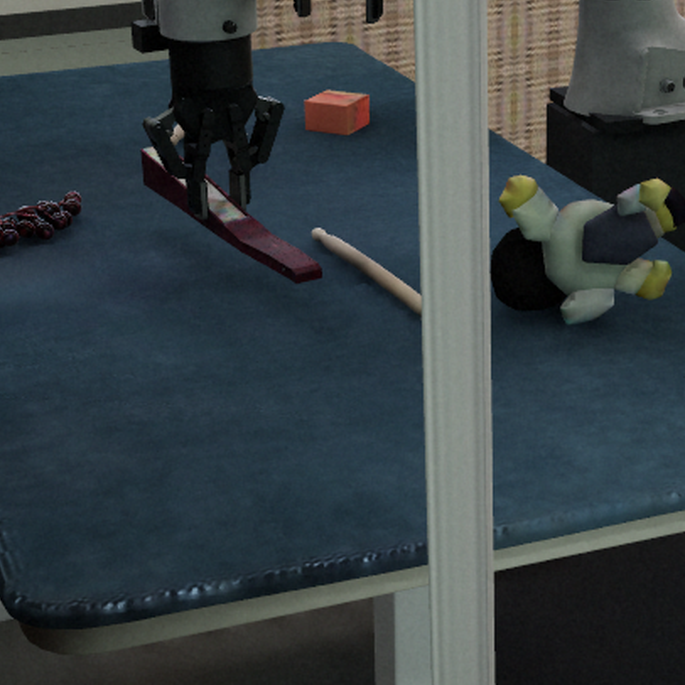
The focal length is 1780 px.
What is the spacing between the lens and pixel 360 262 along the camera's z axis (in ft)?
5.46

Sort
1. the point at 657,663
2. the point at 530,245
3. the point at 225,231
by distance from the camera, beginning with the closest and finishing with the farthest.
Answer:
the point at 530,245 → the point at 225,231 → the point at 657,663

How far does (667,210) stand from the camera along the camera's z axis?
1490 mm

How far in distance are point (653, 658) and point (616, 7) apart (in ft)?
2.48

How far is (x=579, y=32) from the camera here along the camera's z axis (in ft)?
6.97

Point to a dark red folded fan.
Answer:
(287,260)

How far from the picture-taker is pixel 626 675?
2045mm

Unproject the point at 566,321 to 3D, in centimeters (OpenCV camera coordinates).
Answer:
(19.2, -1.8, 153.6)

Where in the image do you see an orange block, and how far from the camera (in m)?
[343, 118], 2.092 m

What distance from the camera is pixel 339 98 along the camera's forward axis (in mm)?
2113

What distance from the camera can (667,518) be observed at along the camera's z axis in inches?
50.14

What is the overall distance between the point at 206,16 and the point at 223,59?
1.76 inches

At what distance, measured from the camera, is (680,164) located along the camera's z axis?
7.027 feet

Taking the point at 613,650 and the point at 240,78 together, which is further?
the point at 613,650

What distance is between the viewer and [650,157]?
2127 mm

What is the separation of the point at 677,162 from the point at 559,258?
0.70m

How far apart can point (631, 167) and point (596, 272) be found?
0.65 metres

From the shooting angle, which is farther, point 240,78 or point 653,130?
point 653,130

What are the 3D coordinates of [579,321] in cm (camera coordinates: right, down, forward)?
(20.4, -1.8, 153.4)
